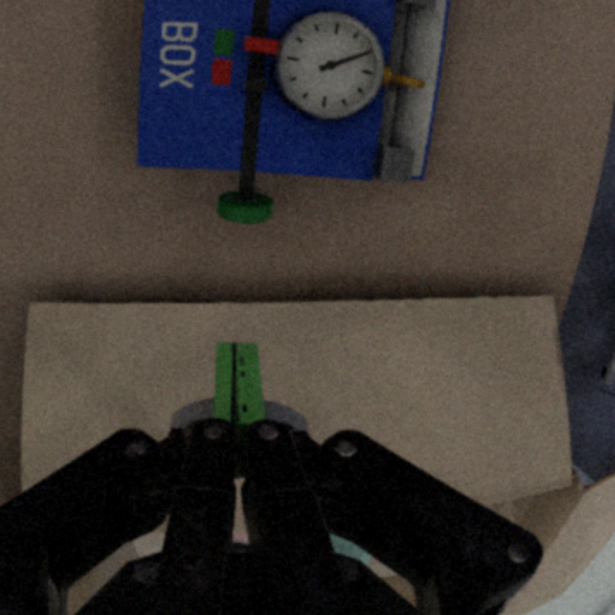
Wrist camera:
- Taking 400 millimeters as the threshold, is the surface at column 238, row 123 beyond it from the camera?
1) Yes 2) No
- 2)
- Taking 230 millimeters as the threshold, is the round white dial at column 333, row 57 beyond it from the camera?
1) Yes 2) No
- 2)
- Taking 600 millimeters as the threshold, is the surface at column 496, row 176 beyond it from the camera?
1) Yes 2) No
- 2)
